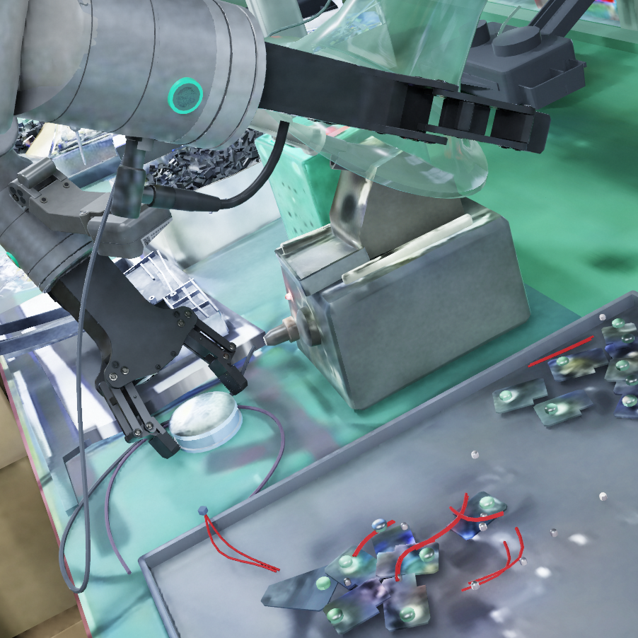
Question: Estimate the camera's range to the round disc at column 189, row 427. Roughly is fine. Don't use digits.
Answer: Seventy-five centimetres.

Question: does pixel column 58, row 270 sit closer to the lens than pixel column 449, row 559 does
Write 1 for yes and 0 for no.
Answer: 0

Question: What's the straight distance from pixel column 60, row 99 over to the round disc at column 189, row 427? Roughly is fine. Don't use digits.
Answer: Forty-three centimetres.

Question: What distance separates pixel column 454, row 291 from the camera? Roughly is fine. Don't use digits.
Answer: Seventy-two centimetres.

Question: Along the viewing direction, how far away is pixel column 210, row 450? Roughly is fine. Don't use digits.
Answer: Seventy-five centimetres.

